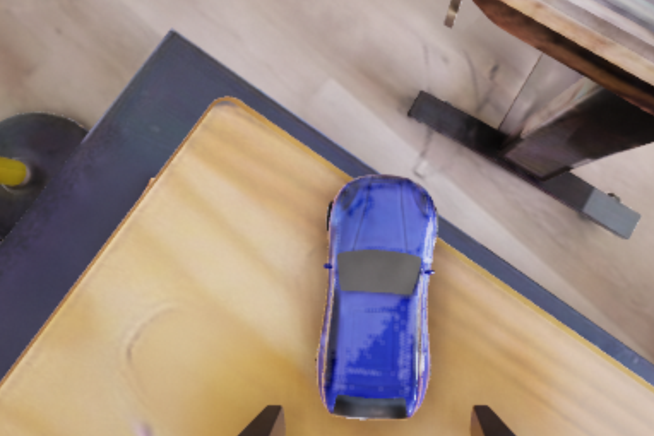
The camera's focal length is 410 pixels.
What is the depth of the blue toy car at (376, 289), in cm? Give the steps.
Physical size ≈ 6.6 cm
Opposite edges: (370, 420), (382, 174)
Size in pixels = sqrt((382 - 370)^2 + (420 - 174)^2) = 246 px
Depth = focal length * physical size / size in pixels = 410 * 6.6 / 246 = 11.0 cm
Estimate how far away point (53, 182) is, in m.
0.667
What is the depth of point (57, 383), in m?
0.128
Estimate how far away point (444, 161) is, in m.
1.085
